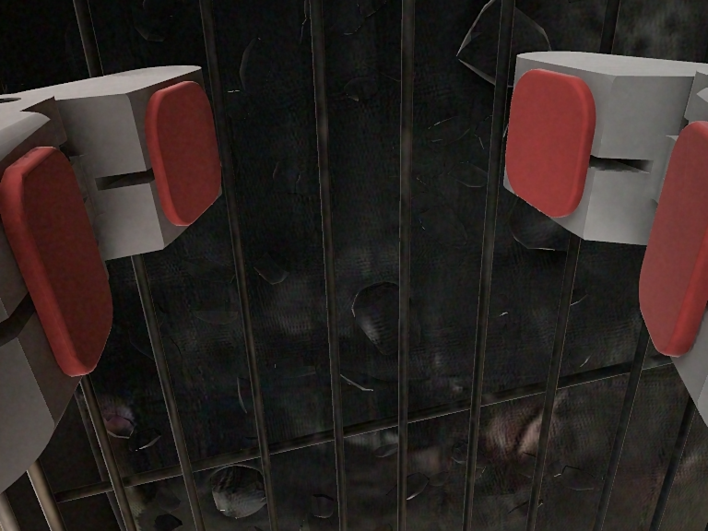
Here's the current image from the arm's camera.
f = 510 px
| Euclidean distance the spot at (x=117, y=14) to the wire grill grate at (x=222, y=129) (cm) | 6.9 |
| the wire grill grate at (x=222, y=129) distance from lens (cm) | 13.0 |
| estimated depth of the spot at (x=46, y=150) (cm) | 6.8 |
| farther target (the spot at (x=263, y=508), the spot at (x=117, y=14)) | spot at (x=263, y=508) |
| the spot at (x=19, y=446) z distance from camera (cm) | 6.2 |
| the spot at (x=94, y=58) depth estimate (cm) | 12.1 |
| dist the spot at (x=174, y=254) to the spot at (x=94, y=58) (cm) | 9.2 |
